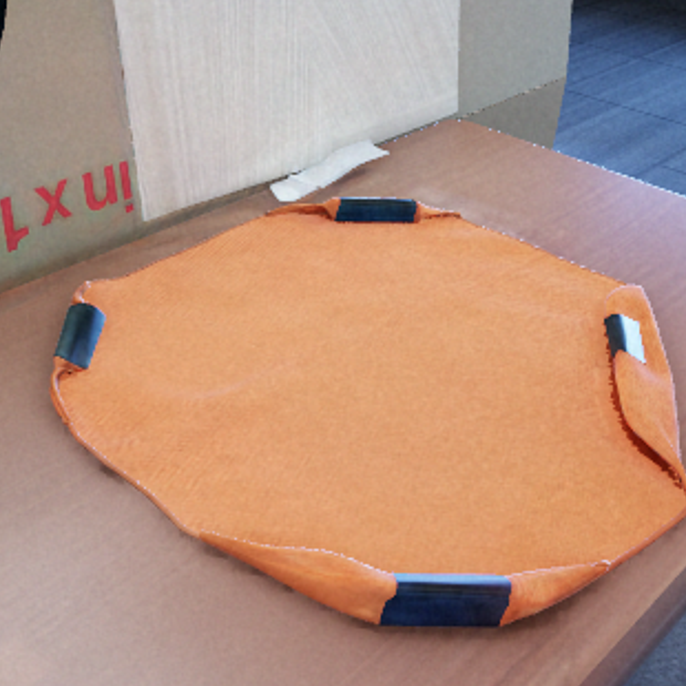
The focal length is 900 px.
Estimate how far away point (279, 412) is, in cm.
40.5
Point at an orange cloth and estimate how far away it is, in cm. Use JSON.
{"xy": [454, 366], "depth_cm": 43.8}
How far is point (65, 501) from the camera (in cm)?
36.1
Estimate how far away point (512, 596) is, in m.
0.31
